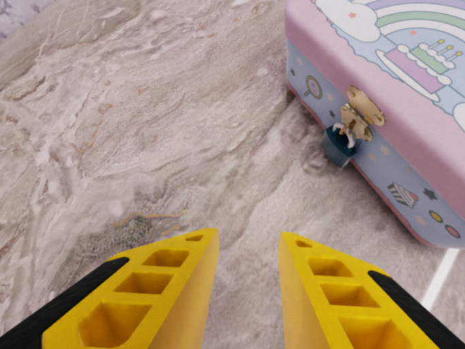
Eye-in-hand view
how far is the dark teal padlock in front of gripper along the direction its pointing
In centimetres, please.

6.6 cm.

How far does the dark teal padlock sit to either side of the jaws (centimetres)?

5.7 cm right.

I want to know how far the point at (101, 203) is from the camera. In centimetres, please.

18.3 cm.

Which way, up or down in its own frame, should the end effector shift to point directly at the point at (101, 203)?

Down.

